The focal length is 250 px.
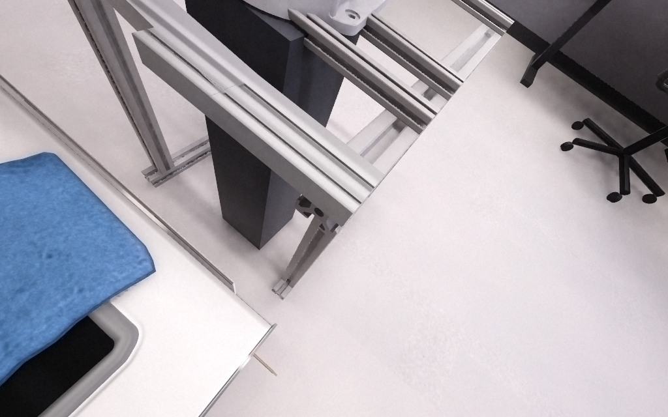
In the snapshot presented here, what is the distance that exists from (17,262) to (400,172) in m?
1.005

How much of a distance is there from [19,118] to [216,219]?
56.1 centimetres

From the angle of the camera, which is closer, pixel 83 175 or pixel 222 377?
pixel 222 377

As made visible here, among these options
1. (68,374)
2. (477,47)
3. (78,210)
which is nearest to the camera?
(68,374)

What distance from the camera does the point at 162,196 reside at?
69.7 cm

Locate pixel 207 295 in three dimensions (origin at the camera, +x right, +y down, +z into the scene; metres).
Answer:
(-0.078, 0.054, 0.156)

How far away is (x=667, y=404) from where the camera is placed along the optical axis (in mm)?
879

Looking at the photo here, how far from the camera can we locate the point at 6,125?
16.7cm

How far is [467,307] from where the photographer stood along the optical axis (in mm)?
822

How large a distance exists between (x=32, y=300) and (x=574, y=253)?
1.565m

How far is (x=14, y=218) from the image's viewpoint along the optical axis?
0.136 m

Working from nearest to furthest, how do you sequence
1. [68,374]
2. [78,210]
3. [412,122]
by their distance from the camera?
1. [68,374]
2. [78,210]
3. [412,122]

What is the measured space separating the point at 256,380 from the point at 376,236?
512 mm

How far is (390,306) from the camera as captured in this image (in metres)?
0.745

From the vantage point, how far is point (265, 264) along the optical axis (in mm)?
694

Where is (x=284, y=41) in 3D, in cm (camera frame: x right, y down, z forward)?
(-4.4, -15.0, 22.6)

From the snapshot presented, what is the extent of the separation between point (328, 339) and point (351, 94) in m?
1.014

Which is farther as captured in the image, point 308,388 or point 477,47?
point 308,388

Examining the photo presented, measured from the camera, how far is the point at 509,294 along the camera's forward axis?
899 millimetres

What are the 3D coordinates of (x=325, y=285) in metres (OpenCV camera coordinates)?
(-0.025, 0.218, 0.717)

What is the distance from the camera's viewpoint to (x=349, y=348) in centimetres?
65.8

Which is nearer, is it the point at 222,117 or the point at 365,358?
the point at 222,117

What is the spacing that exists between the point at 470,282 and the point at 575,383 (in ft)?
1.434
